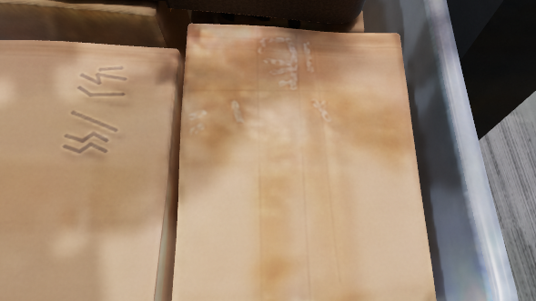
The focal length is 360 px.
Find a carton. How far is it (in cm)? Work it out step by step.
Position in the image: (328, 174)
Edge pixels: (179, 180), (416, 164)
Apparent span = sqrt((416 - 179)^2 + (180 - 164)^2) = 238 px
Actual span: about 16.2 cm
Depth = focal length * actual span / apparent span = 360 * 16.2 / 238 = 24.5 cm
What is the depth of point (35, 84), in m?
0.248
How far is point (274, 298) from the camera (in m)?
0.216
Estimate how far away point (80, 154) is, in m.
0.238
